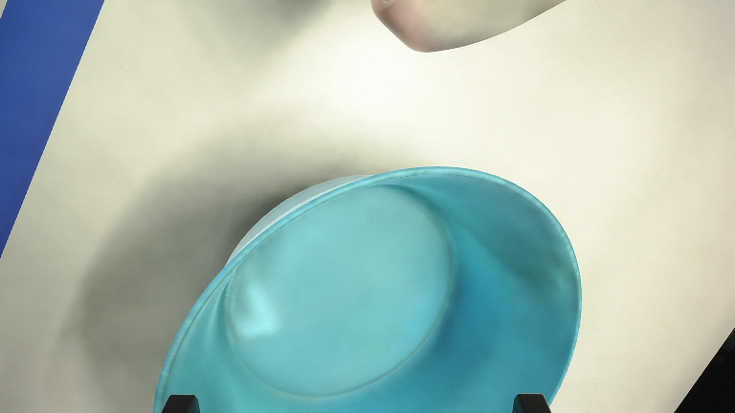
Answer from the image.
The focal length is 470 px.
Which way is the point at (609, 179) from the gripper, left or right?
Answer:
right
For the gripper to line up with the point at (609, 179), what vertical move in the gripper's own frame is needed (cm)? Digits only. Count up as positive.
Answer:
+1.4
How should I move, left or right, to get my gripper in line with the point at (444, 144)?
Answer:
right
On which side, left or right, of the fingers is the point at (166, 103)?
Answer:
left
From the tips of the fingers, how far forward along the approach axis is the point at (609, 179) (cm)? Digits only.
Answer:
15.4
